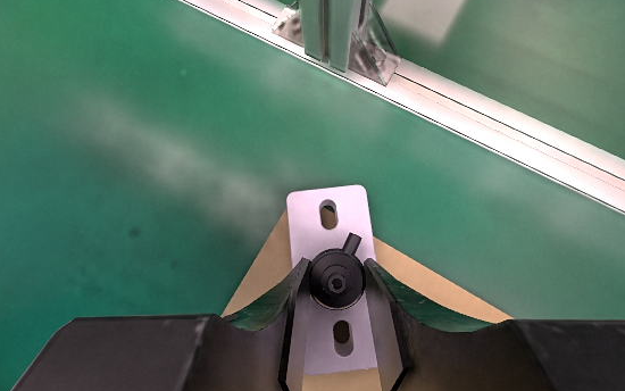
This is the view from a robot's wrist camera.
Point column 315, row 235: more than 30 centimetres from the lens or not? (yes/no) no
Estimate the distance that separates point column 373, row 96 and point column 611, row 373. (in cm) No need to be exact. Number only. 21
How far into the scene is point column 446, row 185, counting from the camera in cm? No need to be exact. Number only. 18
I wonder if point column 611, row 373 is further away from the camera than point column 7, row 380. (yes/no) no
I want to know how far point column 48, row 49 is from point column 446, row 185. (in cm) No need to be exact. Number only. 37
